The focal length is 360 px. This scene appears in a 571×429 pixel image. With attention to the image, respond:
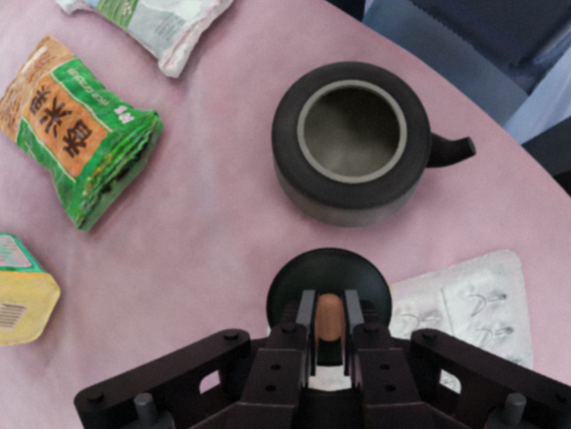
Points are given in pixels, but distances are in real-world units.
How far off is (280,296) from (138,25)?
0.799 ft

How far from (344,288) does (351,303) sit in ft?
0.074

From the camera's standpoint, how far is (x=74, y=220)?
0.795ft

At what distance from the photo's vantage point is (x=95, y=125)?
0.758 feet

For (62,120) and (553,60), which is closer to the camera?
(62,120)

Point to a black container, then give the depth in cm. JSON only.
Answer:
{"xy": [357, 168], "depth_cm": 23.1}

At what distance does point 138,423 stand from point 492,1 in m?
0.454

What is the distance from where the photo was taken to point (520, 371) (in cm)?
7.4

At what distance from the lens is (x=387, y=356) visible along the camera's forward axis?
8.3 centimetres

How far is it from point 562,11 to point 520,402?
371mm

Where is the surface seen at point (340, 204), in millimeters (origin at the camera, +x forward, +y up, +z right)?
(180, 5, 28)

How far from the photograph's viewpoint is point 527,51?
0.322 meters

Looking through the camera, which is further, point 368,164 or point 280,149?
point 368,164

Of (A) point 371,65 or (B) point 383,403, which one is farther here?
(A) point 371,65

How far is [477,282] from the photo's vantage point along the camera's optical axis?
209 mm

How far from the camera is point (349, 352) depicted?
118mm

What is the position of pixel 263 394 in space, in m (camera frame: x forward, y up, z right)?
(0.071, -0.039, -0.005)

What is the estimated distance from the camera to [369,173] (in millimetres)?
229
